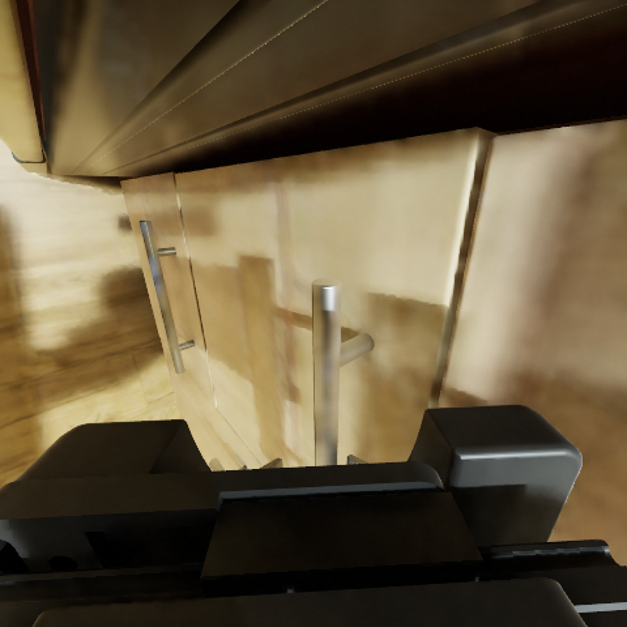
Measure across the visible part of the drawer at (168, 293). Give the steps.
Actual span ≈ 25.4 cm
Edges: (150, 176), (181, 373)
Span in pixels = √((181 - 150)² + (373 - 176)²) = 199 px
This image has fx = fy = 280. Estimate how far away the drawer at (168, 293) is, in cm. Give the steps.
Distance = focal length · actual span / span in pixels = 280 · 25.4 / 199 = 35.7 cm
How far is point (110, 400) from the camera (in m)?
0.69
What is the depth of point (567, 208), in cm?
7.4
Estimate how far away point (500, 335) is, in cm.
9.4
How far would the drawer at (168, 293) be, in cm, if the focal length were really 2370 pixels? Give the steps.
Distance = focal length · actual span / span in pixels = 2370 · 25.4 / 199 = 302.5 cm
